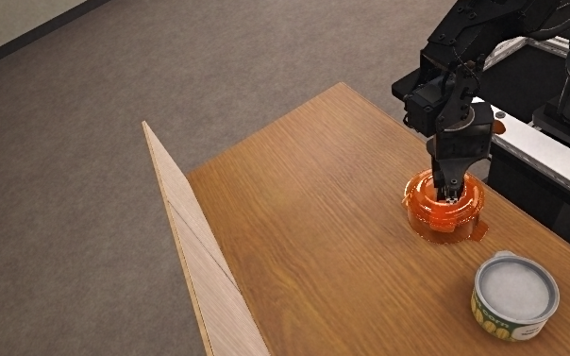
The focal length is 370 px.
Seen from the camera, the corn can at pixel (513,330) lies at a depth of 34.1 centimeters.
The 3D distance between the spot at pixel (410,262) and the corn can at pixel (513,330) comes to 12.6 centimeters.
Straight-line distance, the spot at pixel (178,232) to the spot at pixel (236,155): 32.5 centimeters.
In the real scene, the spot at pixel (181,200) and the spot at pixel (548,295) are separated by 40.5 centimeters, point to point.
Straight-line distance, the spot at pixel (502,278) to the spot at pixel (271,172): 35.8 centimeters.
